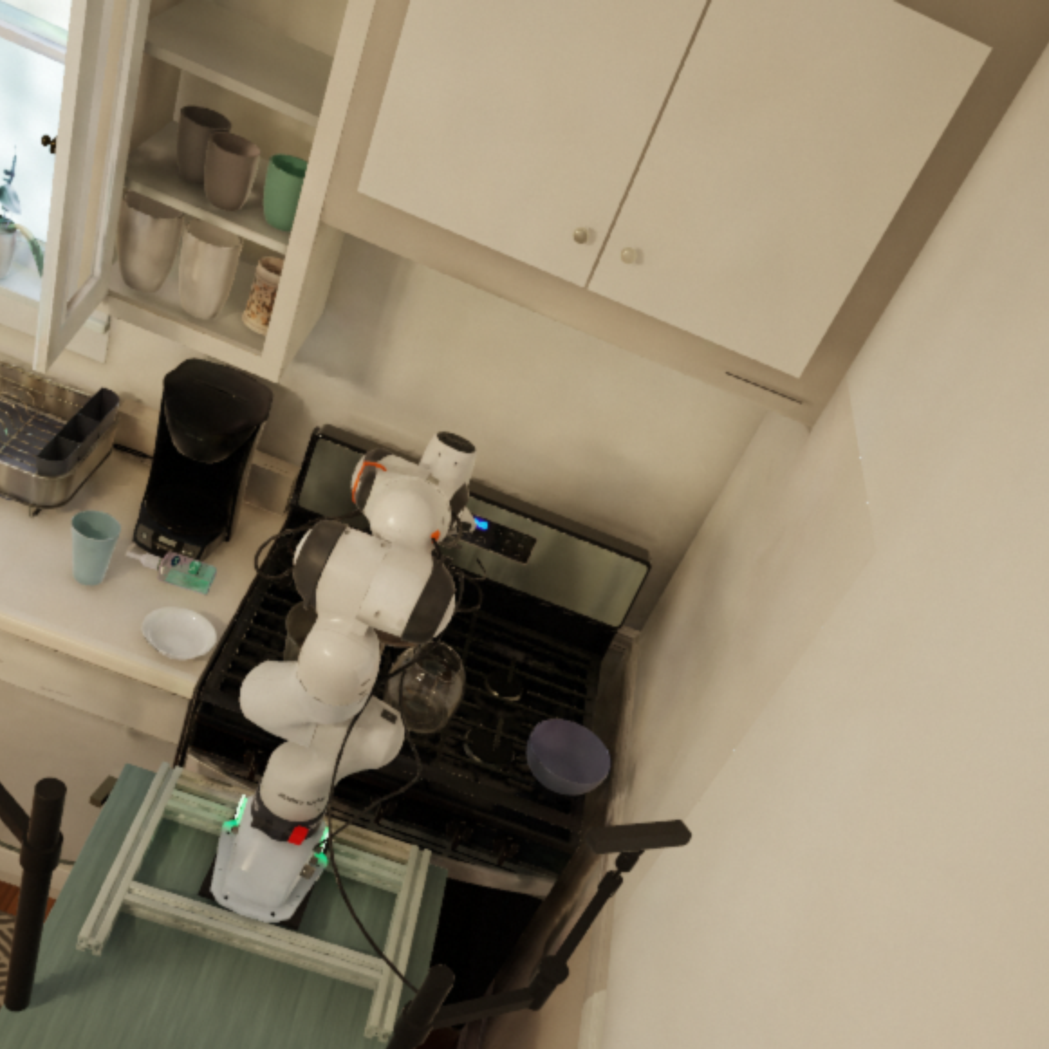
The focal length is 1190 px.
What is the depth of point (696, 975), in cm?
164.2
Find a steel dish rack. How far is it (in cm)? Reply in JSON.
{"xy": [8, 439], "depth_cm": 247.9}
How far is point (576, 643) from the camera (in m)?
2.676
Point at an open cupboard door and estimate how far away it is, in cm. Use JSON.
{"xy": [96, 127], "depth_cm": 174.4}
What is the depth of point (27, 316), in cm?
248.0
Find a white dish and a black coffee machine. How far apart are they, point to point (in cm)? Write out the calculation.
White dish: at (168, 638), depth ≈ 226.0 cm
Black coffee machine: at (221, 448), depth ≈ 230.4 cm
Gap in the image plane ≈ 38.1 cm
Depth gap = 230.4 − 226.0 = 4.4 cm
Distance = √(gap in the image plane² + depth gap²) = √(38.1² + 4.4²) = 38.4 cm
